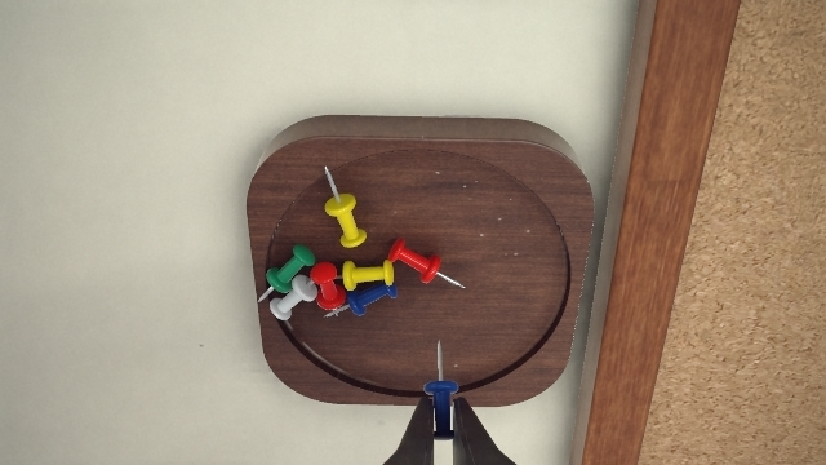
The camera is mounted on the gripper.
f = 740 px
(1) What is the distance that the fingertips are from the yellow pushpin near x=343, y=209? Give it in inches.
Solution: It measures 2.2 in.
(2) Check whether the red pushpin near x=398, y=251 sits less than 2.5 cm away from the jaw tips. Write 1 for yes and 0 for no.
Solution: 0
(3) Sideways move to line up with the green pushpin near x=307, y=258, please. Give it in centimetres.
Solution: Estimate: 3.5 cm to the left.
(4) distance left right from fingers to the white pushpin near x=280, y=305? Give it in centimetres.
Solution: Something like 4.4 cm to the left.
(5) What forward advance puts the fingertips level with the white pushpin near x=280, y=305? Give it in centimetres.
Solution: 3.4 cm along the approach axis.
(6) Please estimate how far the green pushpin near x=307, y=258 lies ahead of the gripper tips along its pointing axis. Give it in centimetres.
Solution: 2.7 cm ahead.
